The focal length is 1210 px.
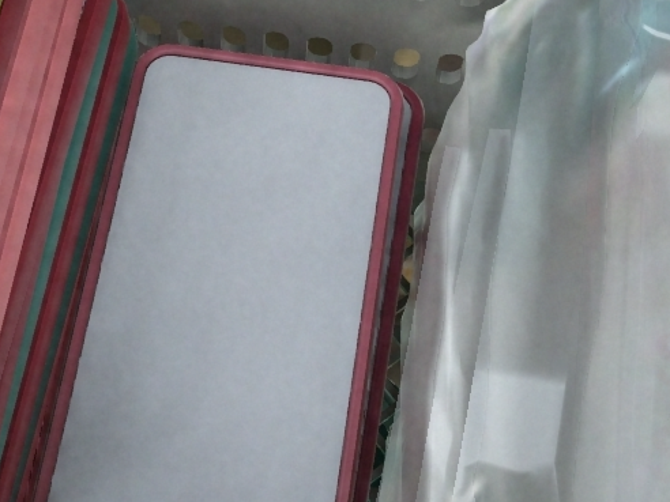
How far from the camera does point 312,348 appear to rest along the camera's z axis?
312 mm

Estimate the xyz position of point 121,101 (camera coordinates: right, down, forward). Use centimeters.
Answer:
(-6.1, -4.3, 34.1)

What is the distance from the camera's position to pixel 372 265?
0.32 meters

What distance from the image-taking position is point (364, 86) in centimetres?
33.9

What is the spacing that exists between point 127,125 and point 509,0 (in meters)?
0.11

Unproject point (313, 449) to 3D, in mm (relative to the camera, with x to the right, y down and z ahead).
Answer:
(-5, 49, 302)

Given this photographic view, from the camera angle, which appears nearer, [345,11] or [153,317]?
[153,317]

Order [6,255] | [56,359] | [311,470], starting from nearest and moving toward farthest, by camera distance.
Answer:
[6,255]
[311,470]
[56,359]

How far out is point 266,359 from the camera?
1.018ft

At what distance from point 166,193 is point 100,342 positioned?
4.5 cm

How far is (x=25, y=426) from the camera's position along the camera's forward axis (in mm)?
295

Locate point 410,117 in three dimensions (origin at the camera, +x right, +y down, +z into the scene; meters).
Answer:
(0.022, -0.039, 0.350)

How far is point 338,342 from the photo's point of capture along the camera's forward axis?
312 millimetres

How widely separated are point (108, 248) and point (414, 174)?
0.290 ft

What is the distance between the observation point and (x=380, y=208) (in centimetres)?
32.5

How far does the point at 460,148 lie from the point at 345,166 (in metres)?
0.03

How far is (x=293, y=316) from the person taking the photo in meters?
0.32

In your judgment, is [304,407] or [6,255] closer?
[6,255]

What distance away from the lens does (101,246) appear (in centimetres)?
31.9

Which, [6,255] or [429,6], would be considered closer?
[6,255]

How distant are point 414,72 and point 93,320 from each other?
127 mm

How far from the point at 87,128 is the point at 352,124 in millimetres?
72

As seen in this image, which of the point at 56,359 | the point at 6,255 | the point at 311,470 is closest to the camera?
the point at 6,255
